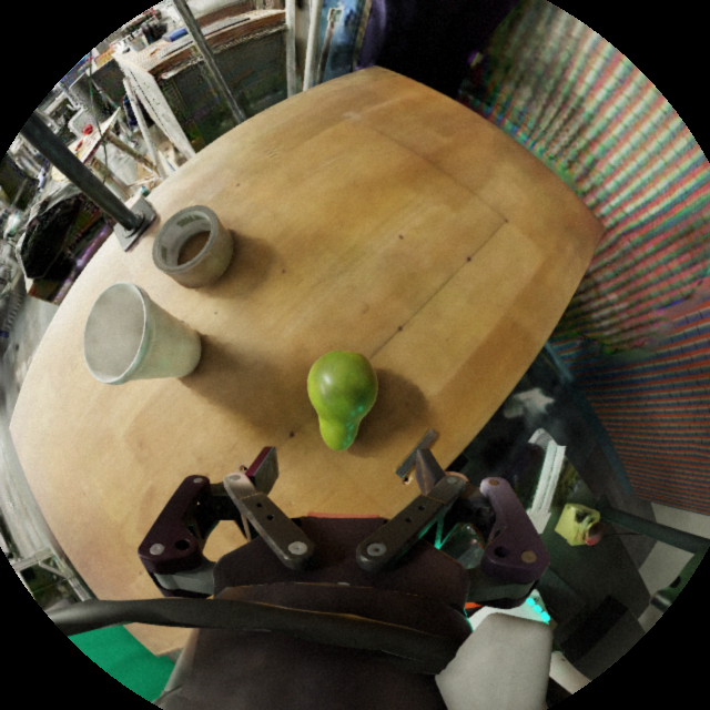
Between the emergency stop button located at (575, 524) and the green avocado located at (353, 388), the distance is 44.9 cm.
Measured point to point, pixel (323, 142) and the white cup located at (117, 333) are 37.8 cm apart.
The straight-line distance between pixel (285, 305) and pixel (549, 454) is 45.4 cm.
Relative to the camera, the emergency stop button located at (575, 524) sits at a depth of 29.5 cm.
